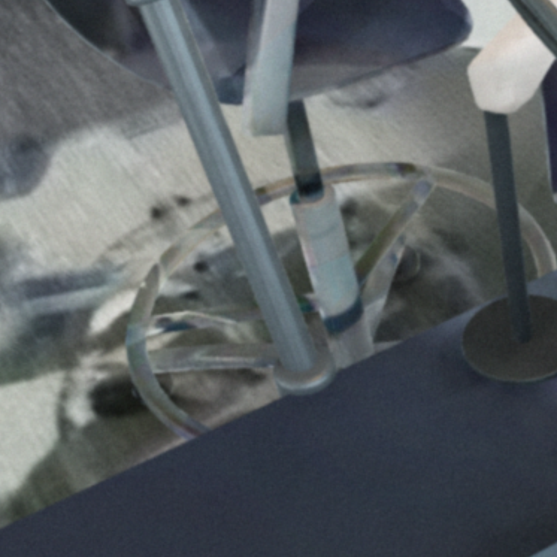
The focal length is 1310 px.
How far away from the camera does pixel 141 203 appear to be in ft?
7.36

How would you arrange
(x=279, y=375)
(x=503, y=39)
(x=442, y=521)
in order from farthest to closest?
(x=279, y=375) → (x=442, y=521) → (x=503, y=39)

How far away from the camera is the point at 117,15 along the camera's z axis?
4.295ft

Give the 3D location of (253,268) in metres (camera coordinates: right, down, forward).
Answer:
(-0.012, -0.005, 0.621)

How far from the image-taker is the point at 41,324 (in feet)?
6.76

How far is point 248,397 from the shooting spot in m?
1.84

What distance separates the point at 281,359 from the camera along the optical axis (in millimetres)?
645

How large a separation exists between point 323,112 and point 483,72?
5.998 feet

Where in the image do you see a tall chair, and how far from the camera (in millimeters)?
[356, 12], 1217 millimeters

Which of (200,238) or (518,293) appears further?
(200,238)

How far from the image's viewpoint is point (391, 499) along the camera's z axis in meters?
0.58

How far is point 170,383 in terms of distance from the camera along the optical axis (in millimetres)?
1851

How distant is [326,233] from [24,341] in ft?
2.46

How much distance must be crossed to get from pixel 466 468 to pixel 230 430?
0.12 m

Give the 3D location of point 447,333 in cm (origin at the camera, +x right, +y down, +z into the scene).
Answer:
(8.4, 2.8, 65.1)

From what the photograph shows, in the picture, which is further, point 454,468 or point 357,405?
point 357,405

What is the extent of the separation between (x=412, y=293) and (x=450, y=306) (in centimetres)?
6.6

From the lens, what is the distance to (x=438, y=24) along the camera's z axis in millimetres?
1186
